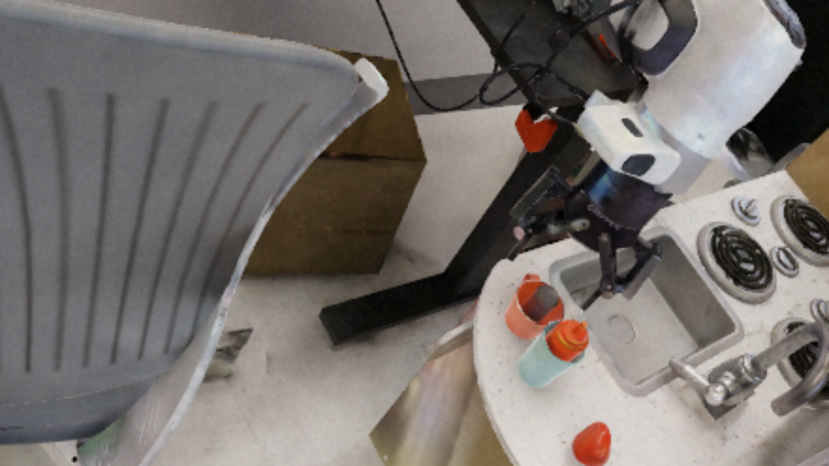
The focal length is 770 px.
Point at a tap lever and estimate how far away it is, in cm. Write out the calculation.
Position in the image: (688, 374)
Edges: (674, 373), (733, 396)
Span in pixels = sqrt((733 - 674)^2 + (396 - 373)^2) = 63 px
Actual span ≈ 6.8 cm
Distance from the camera = focal length * actual span / span in pixels = 770 * 6.8 / 63 = 83.1 cm
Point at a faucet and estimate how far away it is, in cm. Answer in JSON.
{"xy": [818, 329], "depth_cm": 76.7}
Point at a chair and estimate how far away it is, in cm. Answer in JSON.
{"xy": [89, 301], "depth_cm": 55.5}
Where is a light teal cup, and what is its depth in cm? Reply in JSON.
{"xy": [532, 372], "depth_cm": 77.1}
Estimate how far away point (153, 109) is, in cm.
32.9
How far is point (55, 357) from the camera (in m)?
0.599
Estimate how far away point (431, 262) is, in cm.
155.8
